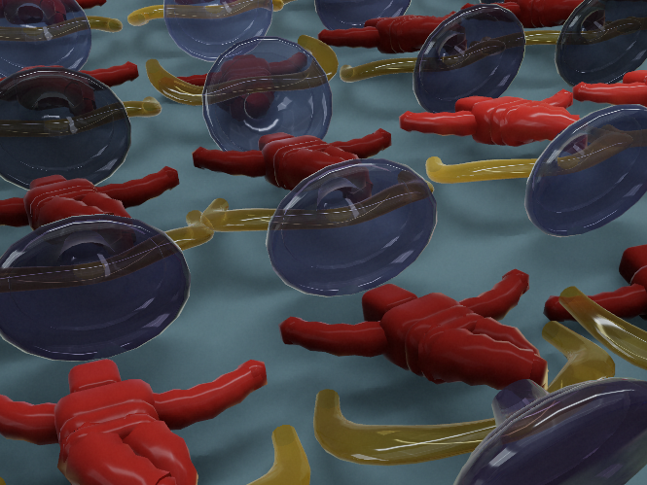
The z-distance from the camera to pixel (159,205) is 20.4 centimeters.
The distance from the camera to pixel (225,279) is 17.9 centimeters.
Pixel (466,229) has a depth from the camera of 19.4 centimeters.
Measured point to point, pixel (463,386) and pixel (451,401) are 0.5 centimeters apart.
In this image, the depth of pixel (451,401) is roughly 14.9 centimeters.
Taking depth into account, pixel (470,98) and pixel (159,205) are 9.3 centimeters apart.
